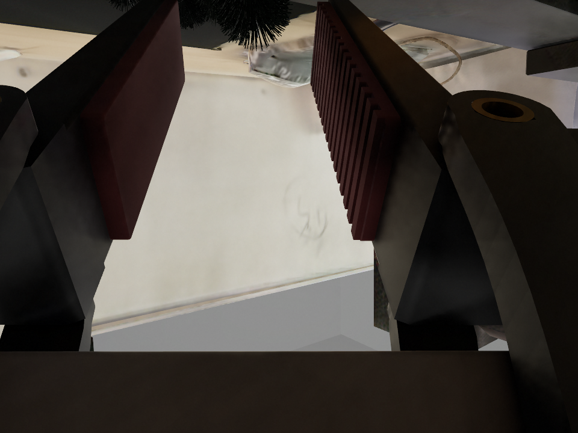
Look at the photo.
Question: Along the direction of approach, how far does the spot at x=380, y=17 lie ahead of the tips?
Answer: about 8.8 centimeters

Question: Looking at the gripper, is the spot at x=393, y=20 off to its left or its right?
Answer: right

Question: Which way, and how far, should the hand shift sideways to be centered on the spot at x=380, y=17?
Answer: right by 5.8 centimeters

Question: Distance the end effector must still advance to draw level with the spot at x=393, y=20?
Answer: about 9.2 centimeters

